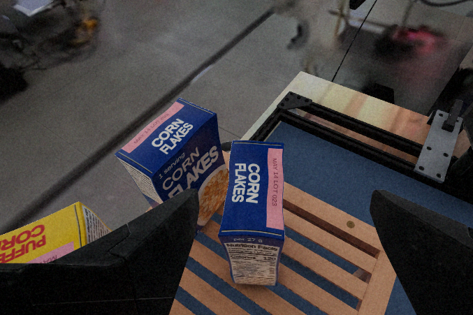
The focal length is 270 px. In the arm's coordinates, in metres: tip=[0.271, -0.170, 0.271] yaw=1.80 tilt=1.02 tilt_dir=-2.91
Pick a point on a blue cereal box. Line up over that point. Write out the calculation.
Blue cereal box: pixel (256, 219)
Going straight down, the gripper lands at: (268, 314)
Offset right in the picture: about -0.012 m
Offset up in the picture: about 0.015 m
Picture right, in the arm's axes = (cos(yaw), sin(yaw)) = (cos(1.80), sin(1.80)) = (-0.227, 0.974)
Picture up, in the arm's axes = (-sin(yaw), cos(yaw)) = (-0.974, -0.227)
Move = offset right * picture right + offset up * picture up = -0.012 * (-0.227, 0.974) + 0.015 * (-0.974, -0.227) = (-0.012, -0.015) m
Goal = tip + move = (0.271, -0.170) + (-0.012, -0.015) = (0.259, -0.185) m
Length of the move = sqrt((-0.012)^2 + (-0.015)^2) = 0.019 m
Lined up already (within 0.02 m)? 0.019 < 0.02, so yes
